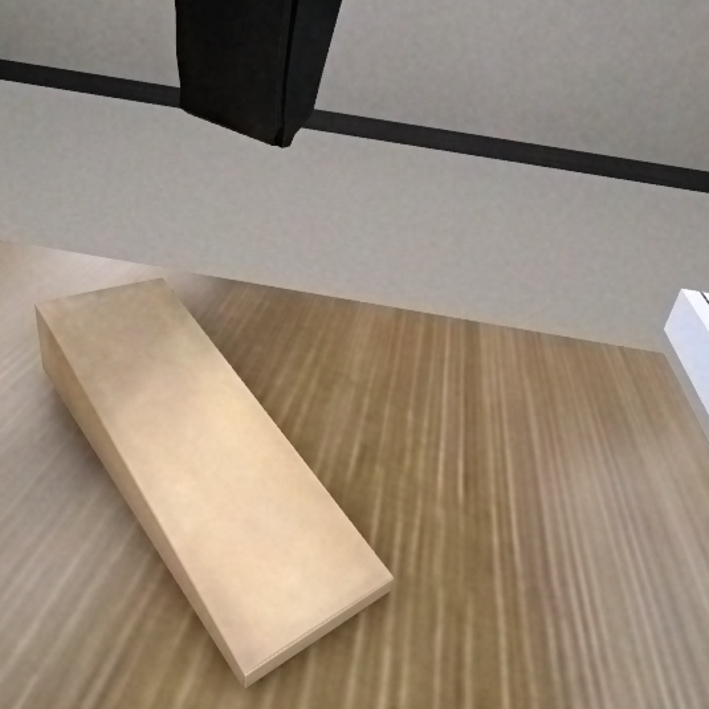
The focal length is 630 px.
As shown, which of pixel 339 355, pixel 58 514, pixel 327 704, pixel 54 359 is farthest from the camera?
pixel 339 355

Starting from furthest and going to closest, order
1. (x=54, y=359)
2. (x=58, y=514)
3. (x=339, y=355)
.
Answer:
(x=339, y=355) > (x=54, y=359) > (x=58, y=514)

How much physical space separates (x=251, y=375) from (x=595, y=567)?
87 mm

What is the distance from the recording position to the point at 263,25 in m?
0.106

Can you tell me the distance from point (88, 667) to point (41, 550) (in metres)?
0.024

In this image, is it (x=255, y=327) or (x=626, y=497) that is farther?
(x=255, y=327)

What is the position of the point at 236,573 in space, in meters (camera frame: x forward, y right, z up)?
(0.101, -0.018, -0.034)

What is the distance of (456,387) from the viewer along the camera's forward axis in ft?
0.528

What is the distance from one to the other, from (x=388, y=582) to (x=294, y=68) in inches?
3.53

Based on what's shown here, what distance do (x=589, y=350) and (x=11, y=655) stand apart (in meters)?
0.156

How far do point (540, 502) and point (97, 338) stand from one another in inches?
3.84

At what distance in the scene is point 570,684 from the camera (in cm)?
9.7

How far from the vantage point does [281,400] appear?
14.9 centimetres

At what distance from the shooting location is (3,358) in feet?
0.495

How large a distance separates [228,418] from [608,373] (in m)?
0.109

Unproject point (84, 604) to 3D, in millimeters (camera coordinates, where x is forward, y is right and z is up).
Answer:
(100, -42, -39)

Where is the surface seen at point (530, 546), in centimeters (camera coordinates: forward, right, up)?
(12.0, 3.4, -3.6)

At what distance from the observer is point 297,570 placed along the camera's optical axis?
0.339 ft

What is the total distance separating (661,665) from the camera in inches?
4.00

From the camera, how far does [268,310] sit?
0.601 ft

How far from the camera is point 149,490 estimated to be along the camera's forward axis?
0.355 feet

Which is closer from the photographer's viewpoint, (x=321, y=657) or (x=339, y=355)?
(x=321, y=657)
